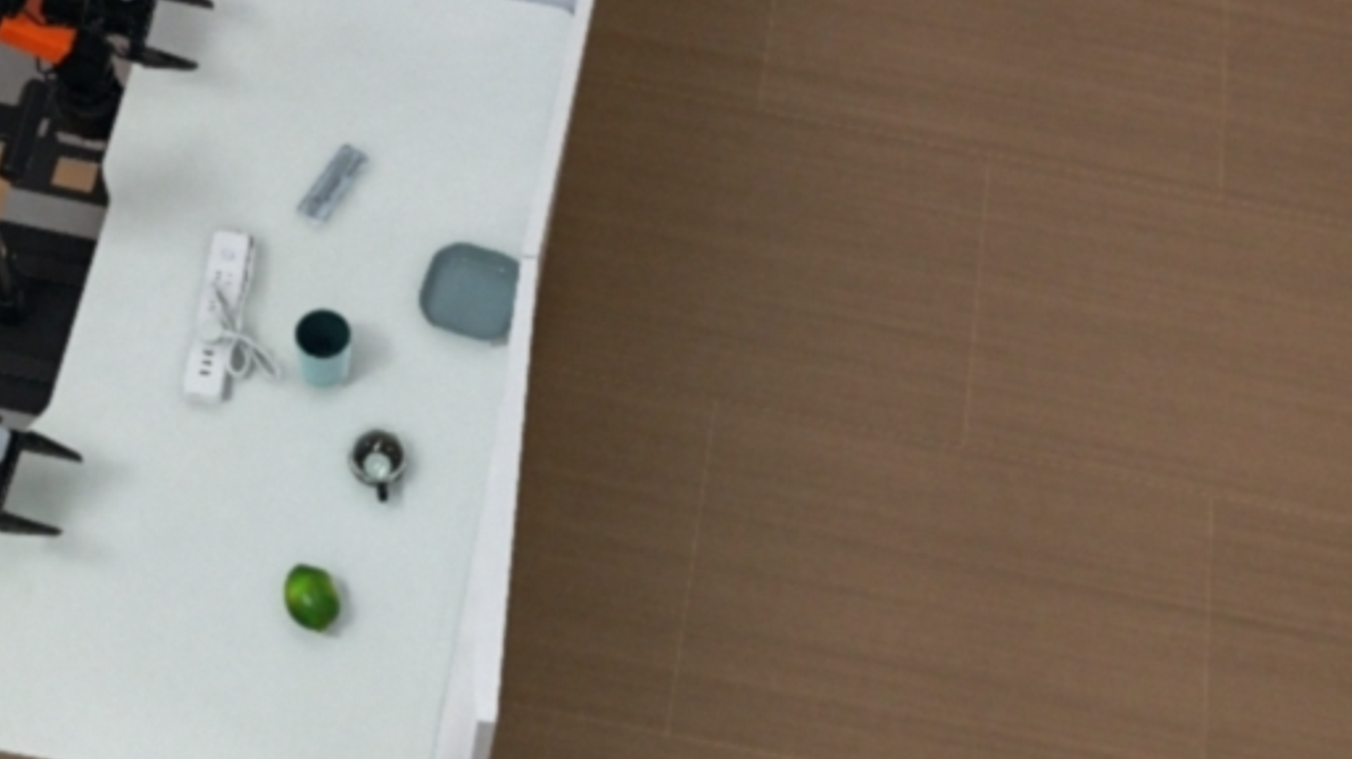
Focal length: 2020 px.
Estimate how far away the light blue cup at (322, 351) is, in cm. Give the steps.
True span ≈ 10.3 cm
Edges: (322, 308), (322, 386)
Apparent span = 386 - 308 = 78 px
Distance = focal length × true span / apparent span = 2020 × 10.3 / 78 = 266.7 cm
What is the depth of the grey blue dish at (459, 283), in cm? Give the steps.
True span ≈ 12.6 cm
Edges: (458, 334), (483, 247)
Apparent span = √((483 - 458)² + (334 - 247)²) = 91 px
Distance = focal length × true span / apparent span = 2020 × 12.6 / 91 = 279.7 cm
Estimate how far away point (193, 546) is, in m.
2.532
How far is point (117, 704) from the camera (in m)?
2.442
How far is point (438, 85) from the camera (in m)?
2.840
